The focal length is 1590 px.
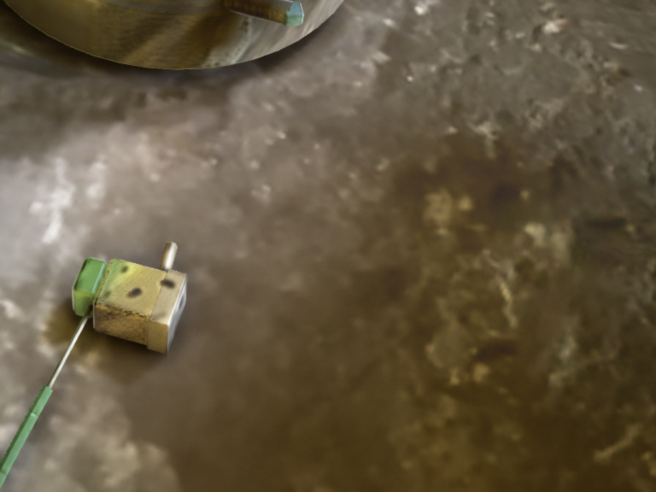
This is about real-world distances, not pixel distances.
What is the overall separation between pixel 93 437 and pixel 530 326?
0.214 m

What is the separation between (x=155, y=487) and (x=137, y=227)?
0.138 meters

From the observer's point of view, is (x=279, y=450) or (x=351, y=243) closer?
(x=279, y=450)

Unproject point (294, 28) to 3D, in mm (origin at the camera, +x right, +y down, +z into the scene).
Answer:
(-17, -112, 821)

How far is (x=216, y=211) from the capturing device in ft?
2.542

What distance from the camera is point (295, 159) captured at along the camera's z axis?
0.800 meters

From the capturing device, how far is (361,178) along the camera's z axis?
2.616 ft

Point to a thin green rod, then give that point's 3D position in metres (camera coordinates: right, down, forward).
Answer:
(44, 391), at (-0.123, 0.063, 0.688)

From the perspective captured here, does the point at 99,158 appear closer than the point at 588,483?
No

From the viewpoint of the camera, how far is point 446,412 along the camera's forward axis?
2.380ft

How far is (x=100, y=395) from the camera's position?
0.708 metres

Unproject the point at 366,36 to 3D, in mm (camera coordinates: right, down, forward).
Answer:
(21, -113, 854)

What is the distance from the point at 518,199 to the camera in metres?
0.802

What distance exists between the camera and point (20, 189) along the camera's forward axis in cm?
76.8

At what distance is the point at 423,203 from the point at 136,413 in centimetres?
18.6

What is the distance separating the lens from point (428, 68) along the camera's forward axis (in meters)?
0.846

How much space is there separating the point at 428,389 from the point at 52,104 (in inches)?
9.49

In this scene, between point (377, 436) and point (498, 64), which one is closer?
point (377, 436)
